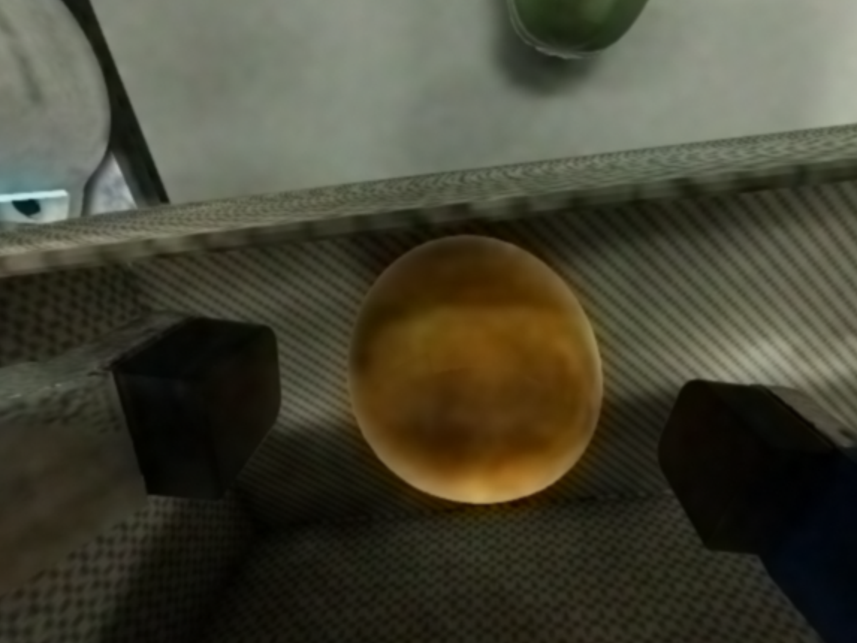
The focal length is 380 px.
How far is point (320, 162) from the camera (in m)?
0.181
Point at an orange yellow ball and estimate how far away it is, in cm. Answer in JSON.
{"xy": [429, 380], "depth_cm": 5.2}
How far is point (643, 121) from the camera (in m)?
0.175
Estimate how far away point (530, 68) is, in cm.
16.6
